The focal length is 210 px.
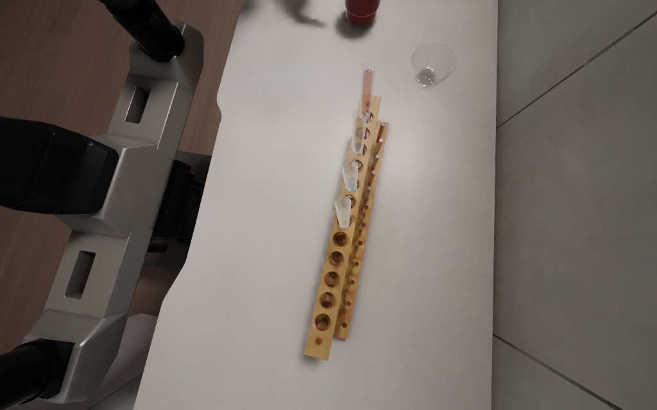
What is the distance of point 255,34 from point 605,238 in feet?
2.276

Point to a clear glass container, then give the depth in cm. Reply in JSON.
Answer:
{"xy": [432, 71], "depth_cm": 44.7}

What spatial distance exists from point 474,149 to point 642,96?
0.201 metres

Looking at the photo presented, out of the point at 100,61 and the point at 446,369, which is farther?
the point at 100,61

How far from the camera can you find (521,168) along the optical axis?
1.175 feet

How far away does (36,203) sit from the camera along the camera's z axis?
336 millimetres

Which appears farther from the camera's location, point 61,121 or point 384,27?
point 61,121

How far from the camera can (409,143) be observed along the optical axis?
424mm

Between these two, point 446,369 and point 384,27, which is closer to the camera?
point 446,369

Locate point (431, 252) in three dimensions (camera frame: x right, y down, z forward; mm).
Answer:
(189, 88, 385)

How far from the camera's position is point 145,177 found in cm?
44.8

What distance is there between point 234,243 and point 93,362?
13.38 inches

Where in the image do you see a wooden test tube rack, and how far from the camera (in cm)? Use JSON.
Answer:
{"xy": [339, 311], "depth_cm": 36.2}

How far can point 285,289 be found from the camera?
1.263ft

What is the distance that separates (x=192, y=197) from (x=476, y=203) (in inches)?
43.98

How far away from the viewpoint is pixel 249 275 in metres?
0.393

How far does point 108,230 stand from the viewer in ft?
1.368

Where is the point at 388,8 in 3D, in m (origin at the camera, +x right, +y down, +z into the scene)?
(0.138, -0.454, 0.484)

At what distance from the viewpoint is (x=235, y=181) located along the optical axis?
42.6 cm
